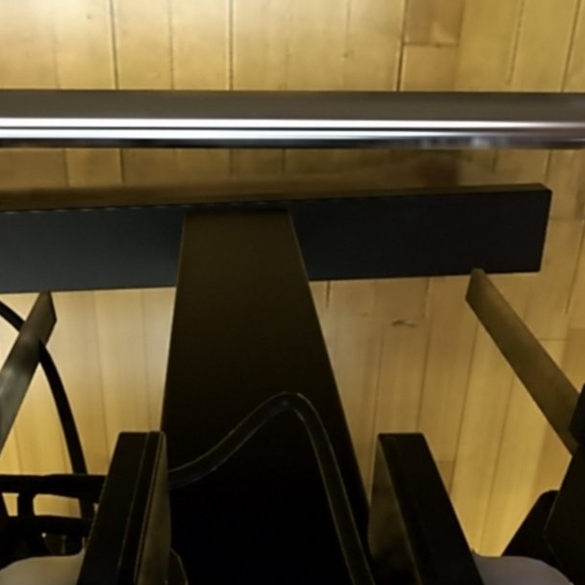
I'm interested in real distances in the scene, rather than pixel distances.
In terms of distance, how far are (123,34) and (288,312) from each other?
0.397 meters

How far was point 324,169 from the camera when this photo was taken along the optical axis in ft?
2.832

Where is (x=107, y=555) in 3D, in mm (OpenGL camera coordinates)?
(-22, -31, -89)

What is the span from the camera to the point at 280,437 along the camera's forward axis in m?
0.407

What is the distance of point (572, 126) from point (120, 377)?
0.879 metres

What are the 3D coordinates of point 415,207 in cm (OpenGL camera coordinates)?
(12.1, 8.3, -79.1)

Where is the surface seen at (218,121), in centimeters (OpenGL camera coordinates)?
(-1.0, 2.2, -10.2)

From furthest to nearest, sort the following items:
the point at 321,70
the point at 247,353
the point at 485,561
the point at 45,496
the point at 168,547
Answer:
the point at 45,496
the point at 321,70
the point at 247,353
the point at 168,547
the point at 485,561

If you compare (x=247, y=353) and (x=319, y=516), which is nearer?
(x=319, y=516)

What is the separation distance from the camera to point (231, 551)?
326mm

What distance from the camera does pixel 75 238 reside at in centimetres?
77.1

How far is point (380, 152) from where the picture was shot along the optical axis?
0.861m

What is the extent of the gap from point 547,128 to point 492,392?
927mm

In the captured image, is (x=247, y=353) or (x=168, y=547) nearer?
(x=168, y=547)

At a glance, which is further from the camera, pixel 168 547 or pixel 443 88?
pixel 443 88

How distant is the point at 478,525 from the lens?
1.079 metres

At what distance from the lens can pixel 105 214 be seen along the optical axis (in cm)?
76.5

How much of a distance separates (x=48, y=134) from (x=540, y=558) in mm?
219

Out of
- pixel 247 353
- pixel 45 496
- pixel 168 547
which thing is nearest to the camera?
pixel 168 547

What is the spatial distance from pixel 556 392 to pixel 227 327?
292 mm

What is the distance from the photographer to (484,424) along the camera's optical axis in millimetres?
1013

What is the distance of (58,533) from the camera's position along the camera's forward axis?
0.229 meters

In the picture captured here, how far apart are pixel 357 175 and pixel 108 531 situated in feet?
2.612
